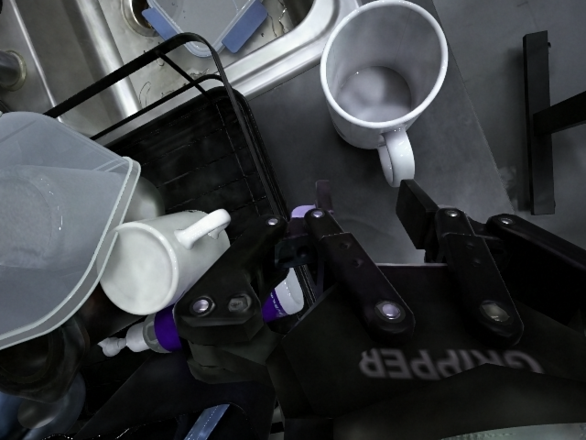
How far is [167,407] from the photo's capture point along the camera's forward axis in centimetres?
20.9

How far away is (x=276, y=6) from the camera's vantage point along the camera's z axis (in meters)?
0.443

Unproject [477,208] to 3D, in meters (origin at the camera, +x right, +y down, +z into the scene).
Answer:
(0.186, -0.012, 0.295)

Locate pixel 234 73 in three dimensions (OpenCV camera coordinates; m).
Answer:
(-0.066, -0.165, 0.332)

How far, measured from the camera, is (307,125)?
0.322m

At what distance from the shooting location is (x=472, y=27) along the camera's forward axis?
3.376ft

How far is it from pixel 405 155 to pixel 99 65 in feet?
1.758

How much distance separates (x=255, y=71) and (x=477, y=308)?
0.326 meters

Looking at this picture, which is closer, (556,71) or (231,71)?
(231,71)

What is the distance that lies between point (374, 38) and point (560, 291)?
0.227 metres

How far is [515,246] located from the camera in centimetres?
11.4

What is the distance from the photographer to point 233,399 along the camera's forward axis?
0.630 feet

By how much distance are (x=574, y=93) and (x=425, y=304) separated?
4.458 ft

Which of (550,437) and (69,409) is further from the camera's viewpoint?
(69,409)

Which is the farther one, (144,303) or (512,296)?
(144,303)

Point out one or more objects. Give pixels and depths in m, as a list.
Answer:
- black dish rack (251, 147): 0.210 m

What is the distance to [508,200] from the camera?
28.9cm

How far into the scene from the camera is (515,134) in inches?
40.56
